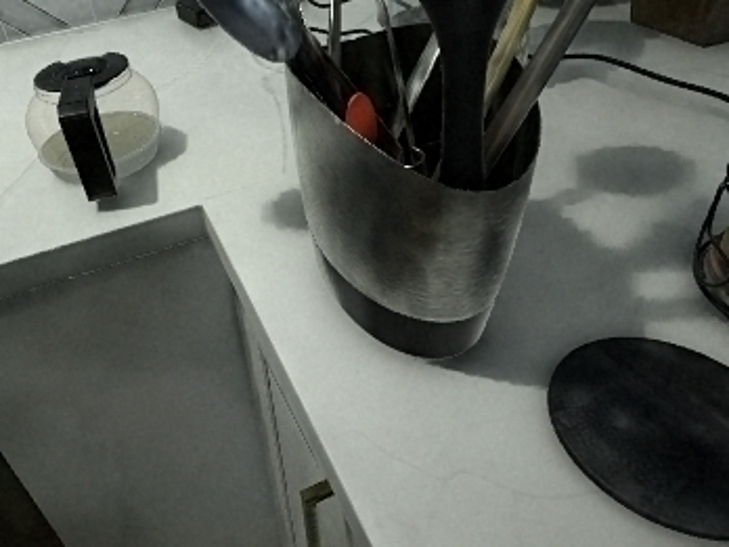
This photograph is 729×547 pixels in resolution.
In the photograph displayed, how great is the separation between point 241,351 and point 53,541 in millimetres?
374

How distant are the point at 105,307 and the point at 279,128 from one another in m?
0.26

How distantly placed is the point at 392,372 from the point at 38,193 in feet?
1.26

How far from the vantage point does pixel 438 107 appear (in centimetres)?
38.7

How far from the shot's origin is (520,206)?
28.2cm

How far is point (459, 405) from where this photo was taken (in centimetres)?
34.0

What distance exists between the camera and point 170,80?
2.265ft

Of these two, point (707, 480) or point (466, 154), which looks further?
point (707, 480)

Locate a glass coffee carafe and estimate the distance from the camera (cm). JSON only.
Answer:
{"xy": [80, 133], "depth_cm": 41.9}

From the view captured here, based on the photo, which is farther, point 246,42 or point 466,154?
point 246,42

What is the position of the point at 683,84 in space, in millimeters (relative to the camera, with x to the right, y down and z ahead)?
(291, -181, 574)

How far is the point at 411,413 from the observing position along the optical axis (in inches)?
13.20

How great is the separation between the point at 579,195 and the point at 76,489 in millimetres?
631

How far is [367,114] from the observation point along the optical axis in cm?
28.9

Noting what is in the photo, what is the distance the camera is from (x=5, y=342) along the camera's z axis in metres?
0.49

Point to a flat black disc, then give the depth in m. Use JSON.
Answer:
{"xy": [623, 411], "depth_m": 0.333}

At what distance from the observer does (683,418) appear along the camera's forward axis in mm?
332

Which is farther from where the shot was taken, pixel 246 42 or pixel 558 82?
pixel 558 82

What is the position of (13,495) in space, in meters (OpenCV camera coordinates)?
(-0.413, 0.259, 0.634)
